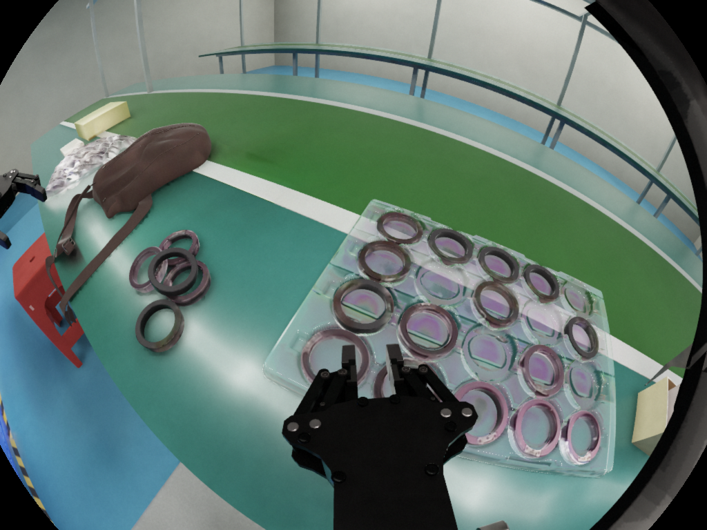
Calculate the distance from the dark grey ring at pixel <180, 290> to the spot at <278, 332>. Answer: roughly 10.9 cm
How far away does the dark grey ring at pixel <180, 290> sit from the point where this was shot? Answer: It's 23.3 cm away.
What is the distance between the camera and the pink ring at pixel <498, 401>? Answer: Somewhere near 19.3 cm.
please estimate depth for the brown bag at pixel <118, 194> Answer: The depth is 32.4 cm.
